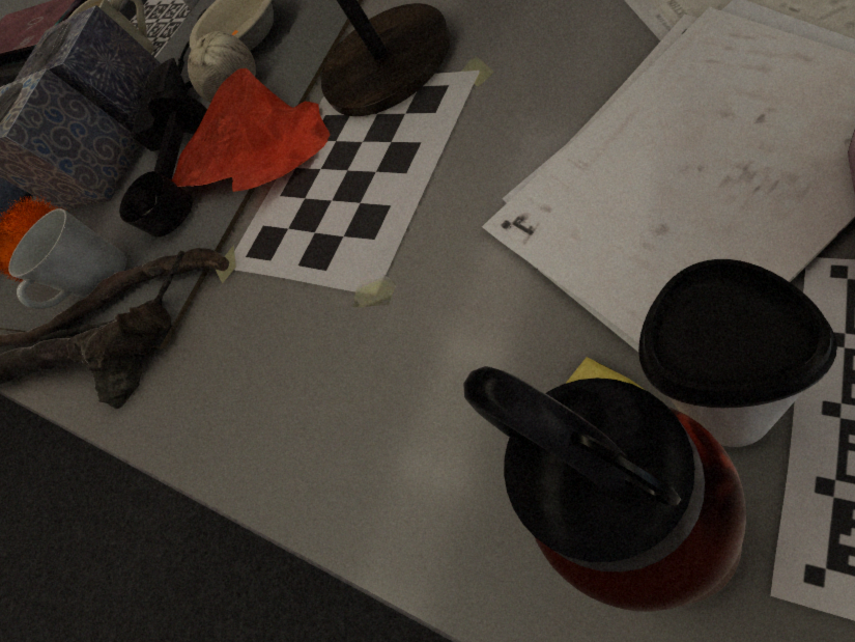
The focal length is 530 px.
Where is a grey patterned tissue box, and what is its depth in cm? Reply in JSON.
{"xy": [45, 122], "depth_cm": 67.0}
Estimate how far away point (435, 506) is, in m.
0.38
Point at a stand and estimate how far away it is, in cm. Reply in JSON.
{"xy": [361, 64], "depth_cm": 64.0}
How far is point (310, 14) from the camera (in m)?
0.77
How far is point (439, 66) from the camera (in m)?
0.61
